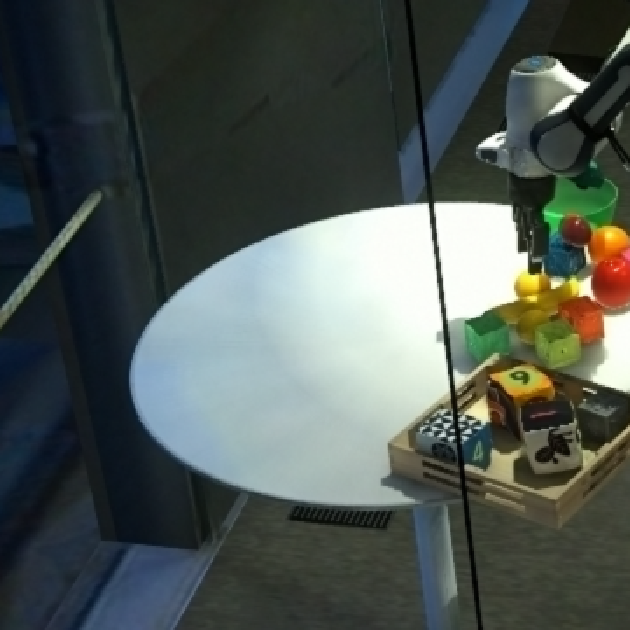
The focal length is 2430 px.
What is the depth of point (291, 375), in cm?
388.6
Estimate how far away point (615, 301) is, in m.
3.914
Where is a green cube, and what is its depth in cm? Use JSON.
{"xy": [487, 335], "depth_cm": 382.6}
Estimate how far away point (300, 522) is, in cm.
535.8
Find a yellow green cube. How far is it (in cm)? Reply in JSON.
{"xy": [559, 342], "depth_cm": 378.4}
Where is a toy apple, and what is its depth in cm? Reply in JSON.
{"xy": [606, 280], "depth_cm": 390.4}
